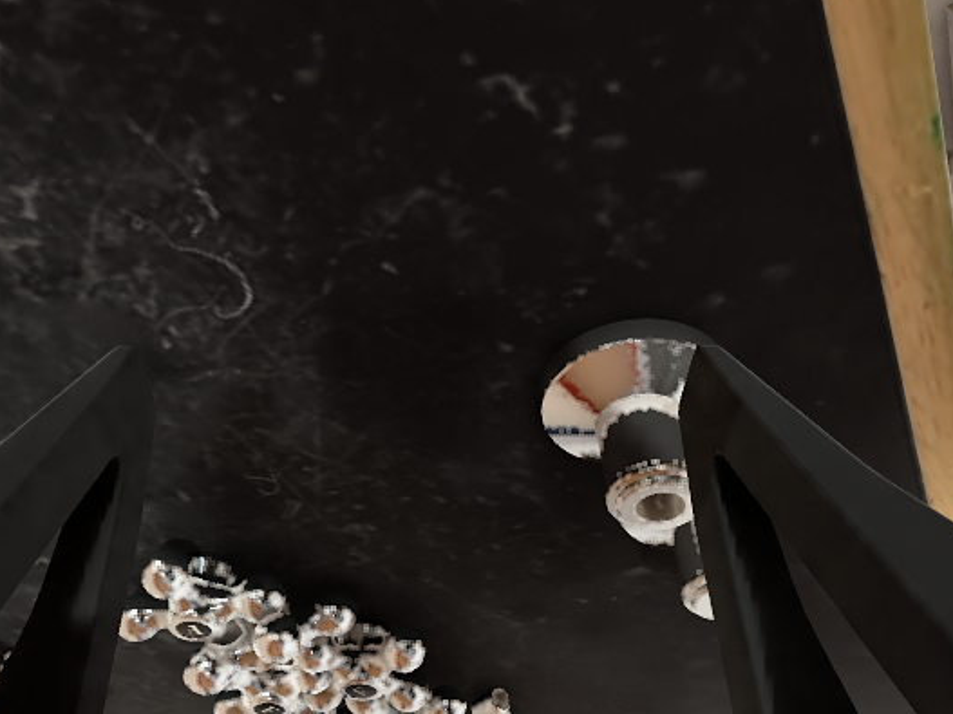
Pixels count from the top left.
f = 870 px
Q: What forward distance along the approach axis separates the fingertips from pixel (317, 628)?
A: Something like 3.1 in.
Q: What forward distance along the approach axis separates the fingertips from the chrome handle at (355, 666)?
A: Something like 2.9 in.
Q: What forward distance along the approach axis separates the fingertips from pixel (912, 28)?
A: Something like 3.7 in.
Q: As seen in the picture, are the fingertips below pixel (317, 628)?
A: No.
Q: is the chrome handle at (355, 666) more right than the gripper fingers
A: no
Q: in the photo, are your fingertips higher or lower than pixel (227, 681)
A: The fingertips are higher in the photo.
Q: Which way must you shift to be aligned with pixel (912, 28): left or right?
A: right
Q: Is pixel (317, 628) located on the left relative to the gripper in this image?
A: yes
